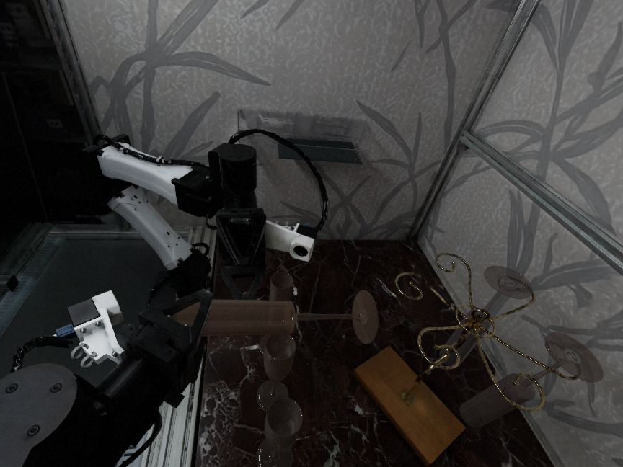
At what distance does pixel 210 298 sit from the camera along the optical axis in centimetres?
34.6

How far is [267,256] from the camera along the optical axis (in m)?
0.968

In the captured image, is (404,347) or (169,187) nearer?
(169,187)

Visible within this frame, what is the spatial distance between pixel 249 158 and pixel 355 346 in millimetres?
552

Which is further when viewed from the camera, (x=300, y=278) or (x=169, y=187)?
(x=300, y=278)

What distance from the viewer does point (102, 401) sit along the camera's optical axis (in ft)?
0.696

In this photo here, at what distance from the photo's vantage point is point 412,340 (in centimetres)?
81.7

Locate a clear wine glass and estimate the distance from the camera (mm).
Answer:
[505,283], 524 mm

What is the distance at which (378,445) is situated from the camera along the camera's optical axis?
61.7cm

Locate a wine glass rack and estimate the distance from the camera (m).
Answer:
(390, 373), 0.714 m

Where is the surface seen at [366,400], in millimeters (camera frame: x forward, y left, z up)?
(680, -117, -367)

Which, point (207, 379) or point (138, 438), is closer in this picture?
point (138, 438)

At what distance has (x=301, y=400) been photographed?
2.148ft

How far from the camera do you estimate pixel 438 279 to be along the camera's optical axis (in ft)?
3.312

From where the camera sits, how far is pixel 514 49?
31.25 inches

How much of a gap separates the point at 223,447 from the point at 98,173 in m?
0.573

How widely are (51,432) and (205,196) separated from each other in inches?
15.03

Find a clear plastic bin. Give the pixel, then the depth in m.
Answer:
[315,130], 0.867 m

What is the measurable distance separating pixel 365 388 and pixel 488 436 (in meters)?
0.262

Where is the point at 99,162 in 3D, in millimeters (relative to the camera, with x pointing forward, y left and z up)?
(543, 398, 132)
